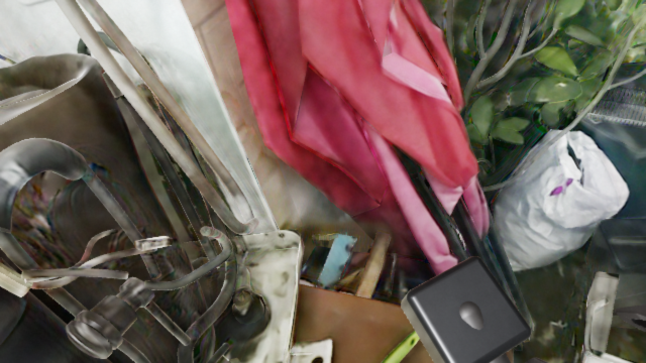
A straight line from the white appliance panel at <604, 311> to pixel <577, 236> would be 18.2 in long.
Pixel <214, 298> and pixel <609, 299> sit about 34.0 in from each other.
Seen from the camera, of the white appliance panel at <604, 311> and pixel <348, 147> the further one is the white appliance panel at <604, 311>.
